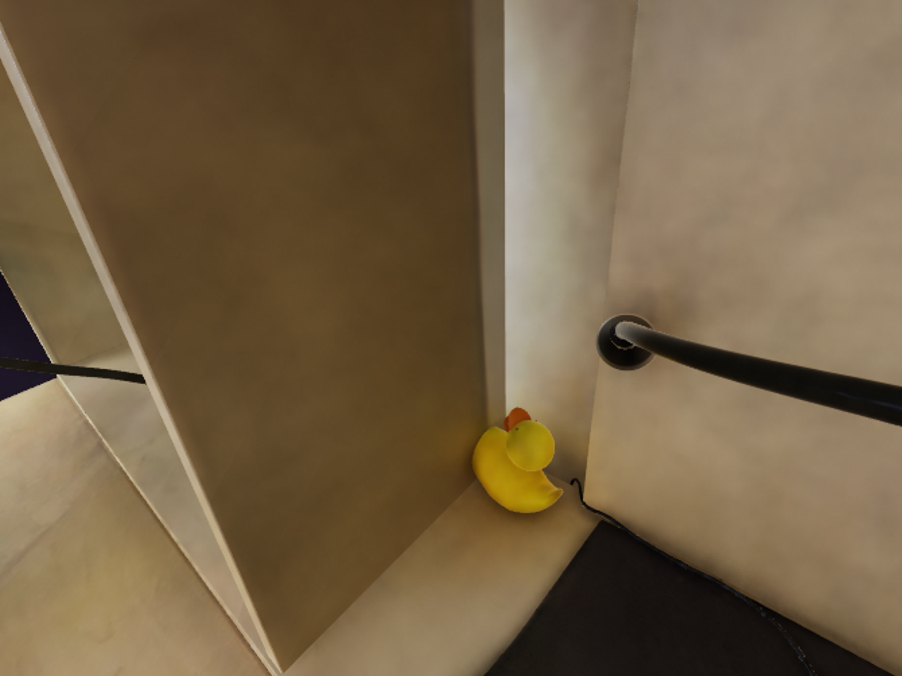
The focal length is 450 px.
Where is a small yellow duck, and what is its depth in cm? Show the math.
Location: (524, 484)
Endpoints: (491, 428), (552, 503)
Size in pixels = sqrt((552 - 491)**2 + (503 - 428)**2) = 97 px
Physical size ~ 7.9 cm
Distance = focal length * physical size / size in pixels = 450 * 7.9 / 97 = 36.6 cm
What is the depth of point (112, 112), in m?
0.148
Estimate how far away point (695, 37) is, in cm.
20.2
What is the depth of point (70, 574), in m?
0.380
